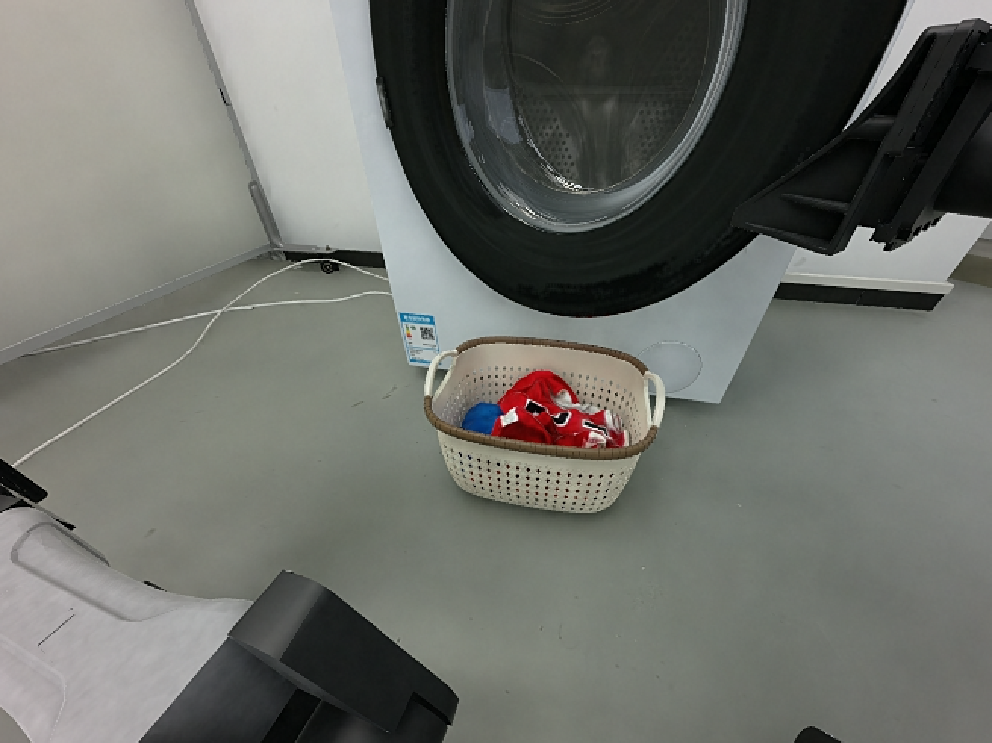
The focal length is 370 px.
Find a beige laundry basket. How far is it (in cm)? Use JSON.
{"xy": [539, 459], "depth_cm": 43.0}
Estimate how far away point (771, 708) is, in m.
0.355
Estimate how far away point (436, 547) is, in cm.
48.1
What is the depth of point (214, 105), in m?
0.974
